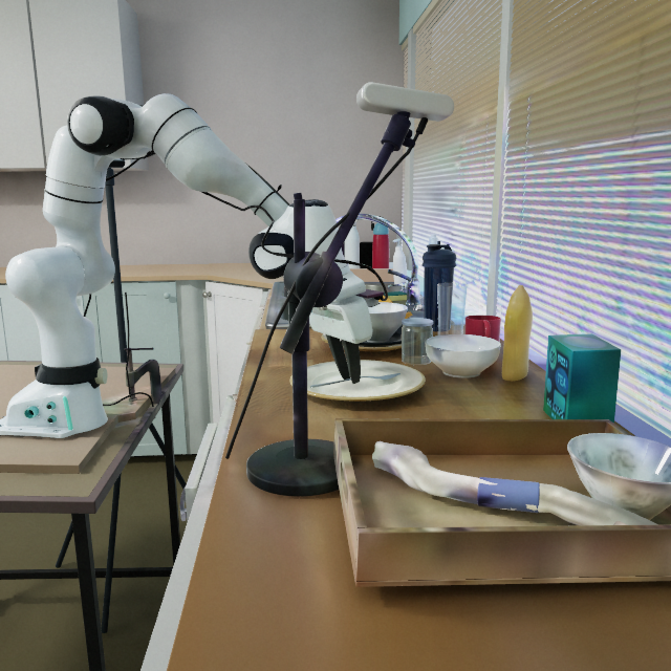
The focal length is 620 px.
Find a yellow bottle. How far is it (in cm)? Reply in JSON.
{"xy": [513, 323], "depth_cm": 122.0}
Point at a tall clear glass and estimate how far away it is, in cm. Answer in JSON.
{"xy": [447, 304], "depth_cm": 154.2}
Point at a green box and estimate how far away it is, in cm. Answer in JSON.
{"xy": [585, 388], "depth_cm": 95.5}
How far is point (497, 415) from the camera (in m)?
1.055
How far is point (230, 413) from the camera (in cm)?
116.5
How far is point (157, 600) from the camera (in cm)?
213.3
